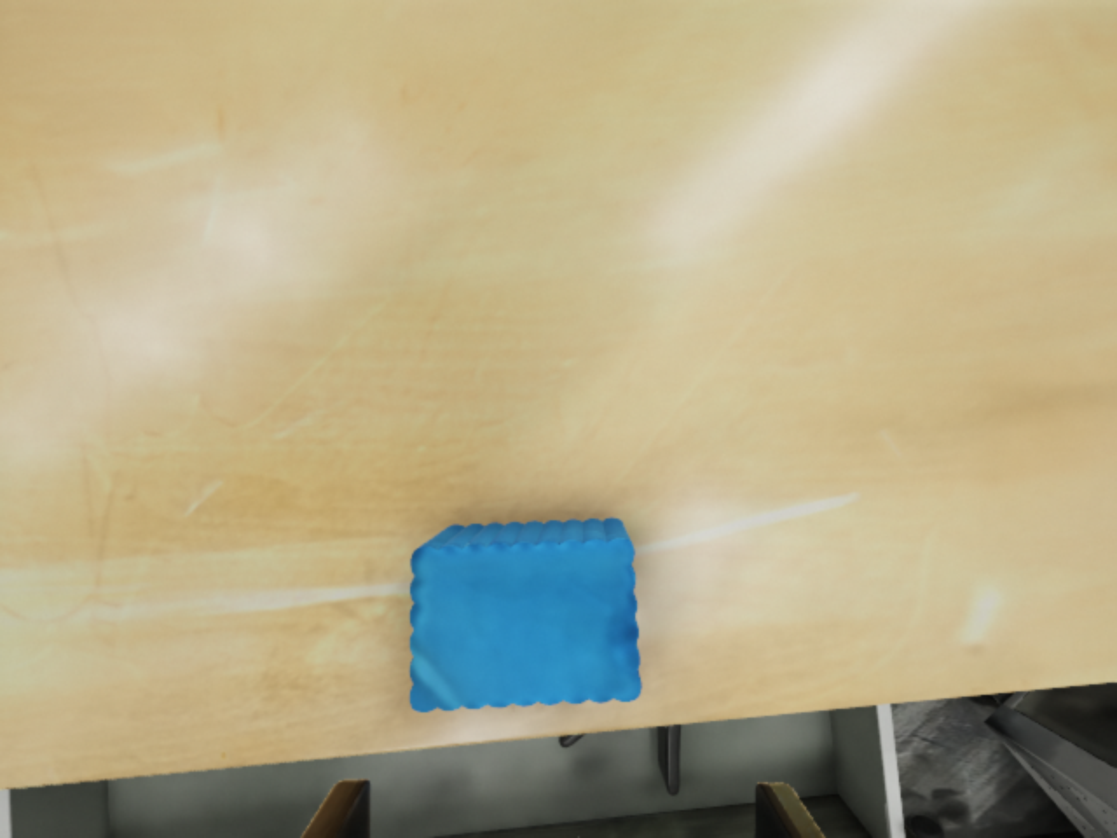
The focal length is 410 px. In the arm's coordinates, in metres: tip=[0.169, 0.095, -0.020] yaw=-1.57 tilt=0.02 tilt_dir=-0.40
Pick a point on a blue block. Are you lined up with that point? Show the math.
Blue block: at (498, 629)
Spot straight below the gripper: (560, 678)
Gap right in the picture ~ -0.018 m
Gap up in the picture ~ 0.030 m
Picture right, in the arm's axes = (cos(yaw), sin(yaw)) = (cos(-1.57), sin(-1.57)) = (0.001, -1.000)
Picture up, in the arm's axes = (-sin(yaw), cos(yaw)) = (1.000, 0.001)
Move = gap right * picture right + gap up * picture up = -0.018 * (0.001, -1.000) + 0.030 * (1.000, 0.001) = (0.030, 0.018) m
Goal = tip + move = (0.169, 0.095) + (0.030, 0.018) = (0.199, 0.113) m
Length of the move = sqrt(0.030**2 + 0.018**2) = 0.035 m
Lined up (within 0.02 m)? 0.035 >= 0.02, so no
